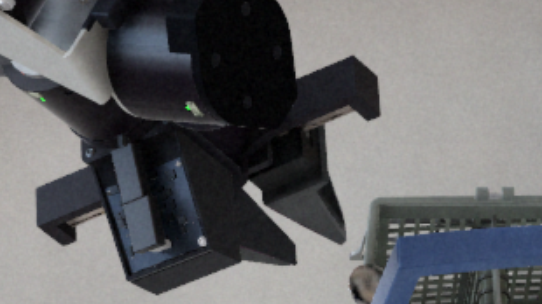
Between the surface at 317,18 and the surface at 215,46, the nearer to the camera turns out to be the surface at 215,46.
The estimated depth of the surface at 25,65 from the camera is 1.80 m.
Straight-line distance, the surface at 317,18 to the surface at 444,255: 0.33 m.
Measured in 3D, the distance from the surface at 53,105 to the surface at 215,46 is 0.10 m.
